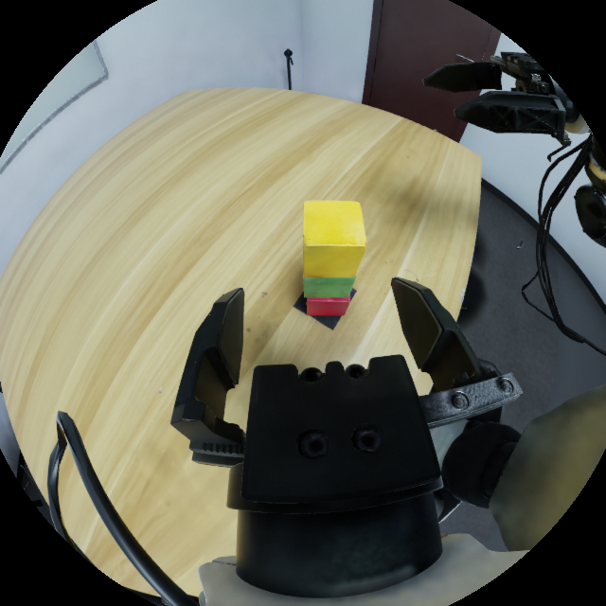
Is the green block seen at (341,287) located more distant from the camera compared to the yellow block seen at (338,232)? Yes
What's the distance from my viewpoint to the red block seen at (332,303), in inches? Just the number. 8.1
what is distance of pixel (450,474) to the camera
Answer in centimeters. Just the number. 23.1
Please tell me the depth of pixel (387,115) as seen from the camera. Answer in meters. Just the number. 0.440
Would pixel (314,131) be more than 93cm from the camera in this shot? No
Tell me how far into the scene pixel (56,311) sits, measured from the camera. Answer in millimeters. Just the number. 248
